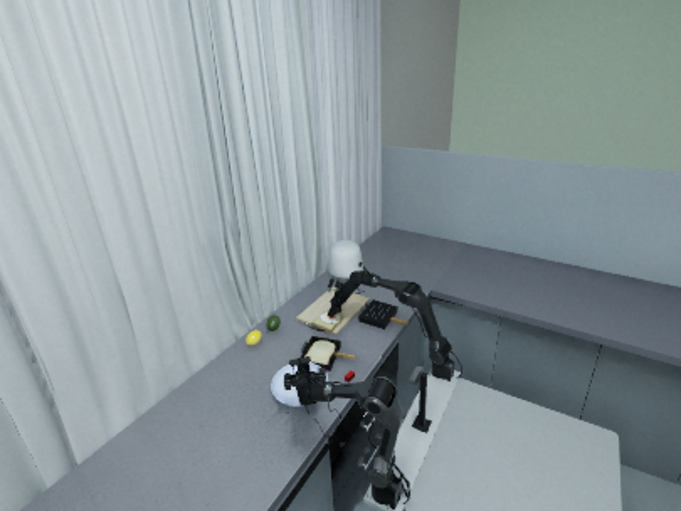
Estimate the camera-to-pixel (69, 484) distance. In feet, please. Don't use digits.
four feet
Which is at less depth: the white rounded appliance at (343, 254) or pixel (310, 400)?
pixel (310, 400)
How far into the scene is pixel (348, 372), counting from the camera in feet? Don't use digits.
five feet
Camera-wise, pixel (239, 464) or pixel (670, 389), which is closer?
pixel (239, 464)
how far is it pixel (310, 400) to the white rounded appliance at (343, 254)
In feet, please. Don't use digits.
four feet
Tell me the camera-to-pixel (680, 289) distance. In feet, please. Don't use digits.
seven feet
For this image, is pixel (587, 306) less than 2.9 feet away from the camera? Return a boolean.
false
